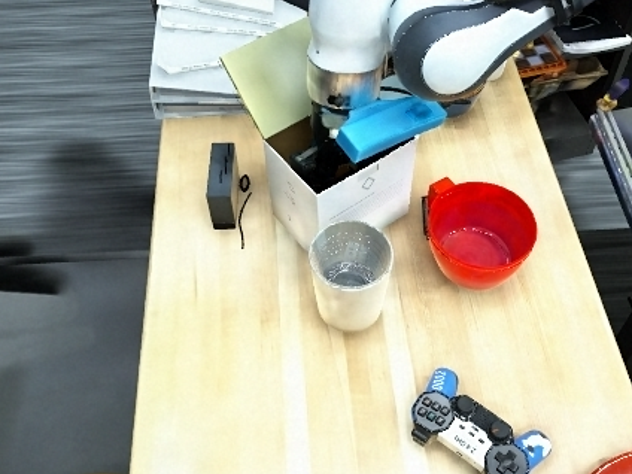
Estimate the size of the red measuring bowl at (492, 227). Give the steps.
Actual size ≈ 14.4 cm
Edges: (471, 289), (487, 182)
Size in the image = √((487 - 471)² + (289 - 182)²) = 108 px
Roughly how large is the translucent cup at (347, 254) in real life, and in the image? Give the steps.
Actual size ≈ 9.5 cm
Edges: (310, 254), (391, 254)
Size in the image = 391 - 310 = 81 px
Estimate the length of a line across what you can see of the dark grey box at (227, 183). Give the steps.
Actual size ≈ 12.0 cm
Edges: (223, 229), (232, 143)
Size in the image = √((232 - 223)² + (229 - 143)²) = 86 px
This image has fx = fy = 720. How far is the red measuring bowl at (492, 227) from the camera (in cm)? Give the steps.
Depth = focal length · actual size / size in the image = 720 · 14.4 / 108 = 96.0 cm
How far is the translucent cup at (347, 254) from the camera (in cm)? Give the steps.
Depth = focal length · actual size / size in the image = 720 · 9.5 / 81 = 84.4 cm
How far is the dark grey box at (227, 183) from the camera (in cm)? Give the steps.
Depth = focal length · actual size / size in the image = 720 · 12.0 / 86 = 100.5 cm
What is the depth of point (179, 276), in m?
0.953
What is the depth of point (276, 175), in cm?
92.5
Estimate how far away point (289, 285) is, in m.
0.947
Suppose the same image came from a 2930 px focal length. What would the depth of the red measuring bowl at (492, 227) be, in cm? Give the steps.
Depth = focal length · actual size / size in the image = 2930 · 14.4 / 108 = 390.7 cm
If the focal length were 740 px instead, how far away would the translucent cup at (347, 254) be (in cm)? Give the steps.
Depth = focal length · actual size / size in the image = 740 · 9.5 / 81 = 86.8 cm
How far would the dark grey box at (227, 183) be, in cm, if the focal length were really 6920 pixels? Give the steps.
Depth = focal length · actual size / size in the image = 6920 · 12.0 / 86 = 965.6 cm
